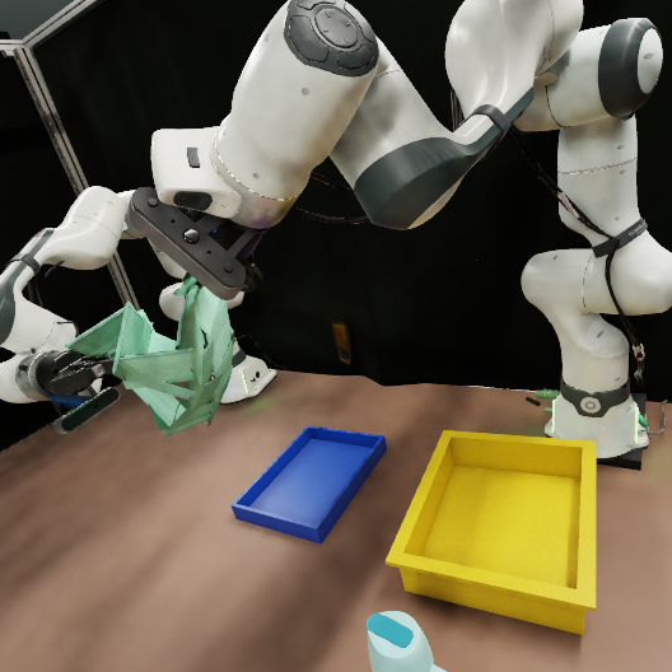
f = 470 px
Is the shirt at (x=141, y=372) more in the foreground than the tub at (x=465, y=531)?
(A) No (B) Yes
B
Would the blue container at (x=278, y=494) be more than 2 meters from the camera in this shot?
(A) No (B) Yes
A
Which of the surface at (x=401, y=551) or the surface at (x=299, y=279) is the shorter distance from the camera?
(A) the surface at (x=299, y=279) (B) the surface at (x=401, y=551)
B
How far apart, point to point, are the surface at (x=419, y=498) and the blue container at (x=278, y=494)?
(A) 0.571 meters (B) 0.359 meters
B
